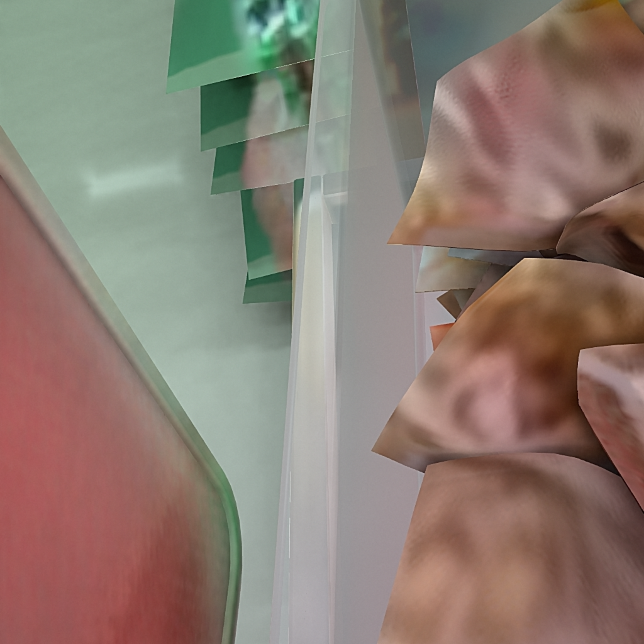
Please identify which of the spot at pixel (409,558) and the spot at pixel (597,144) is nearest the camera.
The spot at pixel (409,558)
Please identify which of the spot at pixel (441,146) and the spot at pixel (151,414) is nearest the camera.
The spot at pixel (151,414)
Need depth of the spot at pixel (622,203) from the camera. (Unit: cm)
17.1 cm
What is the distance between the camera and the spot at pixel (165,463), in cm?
17.4 cm
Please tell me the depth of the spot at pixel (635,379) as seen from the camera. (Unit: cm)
15.7 cm
